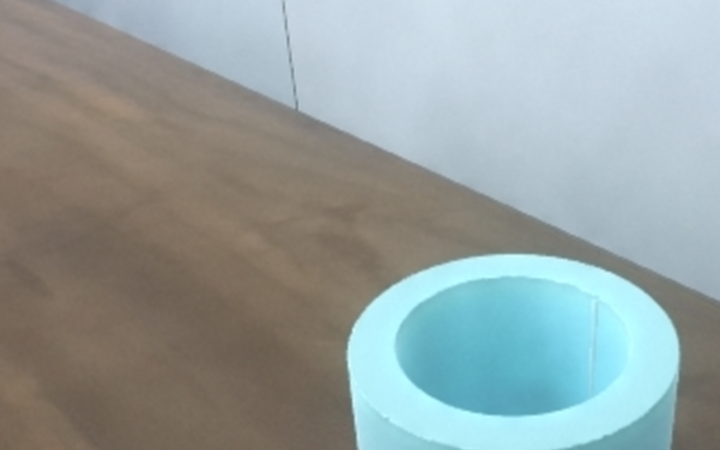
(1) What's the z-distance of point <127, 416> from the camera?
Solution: 0.295 m.
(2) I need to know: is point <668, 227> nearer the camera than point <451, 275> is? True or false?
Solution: False.
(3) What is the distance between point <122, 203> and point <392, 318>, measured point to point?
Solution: 0.263 m.
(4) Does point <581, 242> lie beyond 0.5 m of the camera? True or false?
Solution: False.
